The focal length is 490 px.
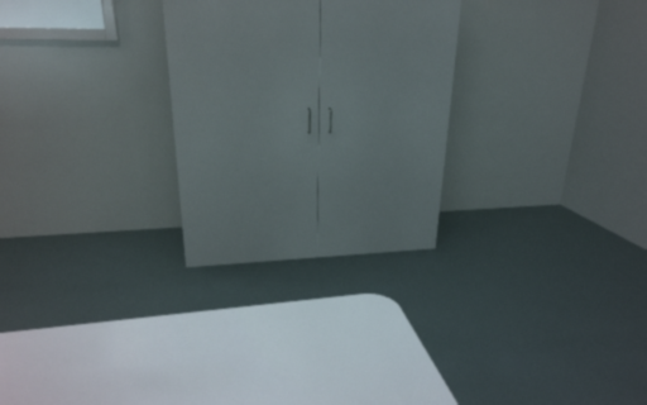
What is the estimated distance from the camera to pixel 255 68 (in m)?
1.963

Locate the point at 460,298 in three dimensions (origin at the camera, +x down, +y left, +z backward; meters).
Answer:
(0.388, -0.558, -1.988)

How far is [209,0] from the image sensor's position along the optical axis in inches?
72.64

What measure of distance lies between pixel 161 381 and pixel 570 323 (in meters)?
1.800

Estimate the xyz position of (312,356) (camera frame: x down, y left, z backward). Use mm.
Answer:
(139, 10, -443)

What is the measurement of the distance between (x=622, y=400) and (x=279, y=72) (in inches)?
64.27

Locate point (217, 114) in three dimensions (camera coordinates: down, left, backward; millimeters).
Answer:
(-358, 431, -1993)

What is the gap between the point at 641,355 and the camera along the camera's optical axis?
1.659m

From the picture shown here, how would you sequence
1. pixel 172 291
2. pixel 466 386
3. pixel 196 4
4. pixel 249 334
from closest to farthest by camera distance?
pixel 249 334 → pixel 466 386 → pixel 196 4 → pixel 172 291

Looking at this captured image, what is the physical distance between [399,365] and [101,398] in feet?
0.817

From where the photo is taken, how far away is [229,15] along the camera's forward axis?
1.877 metres

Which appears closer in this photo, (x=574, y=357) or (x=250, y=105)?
(x=574, y=357)

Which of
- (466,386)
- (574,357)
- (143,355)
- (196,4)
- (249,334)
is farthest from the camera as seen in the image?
(196,4)

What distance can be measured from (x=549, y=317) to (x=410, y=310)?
528 mm

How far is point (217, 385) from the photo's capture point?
406mm

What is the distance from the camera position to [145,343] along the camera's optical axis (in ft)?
1.498

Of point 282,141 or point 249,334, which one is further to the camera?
point 282,141

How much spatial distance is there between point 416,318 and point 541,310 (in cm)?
50.6

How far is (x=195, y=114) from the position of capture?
6.480 feet

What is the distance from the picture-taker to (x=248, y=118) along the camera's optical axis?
6.637 feet

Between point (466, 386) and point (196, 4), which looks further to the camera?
point (196, 4)

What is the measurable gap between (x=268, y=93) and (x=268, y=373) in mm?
1703

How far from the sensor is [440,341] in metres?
1.713
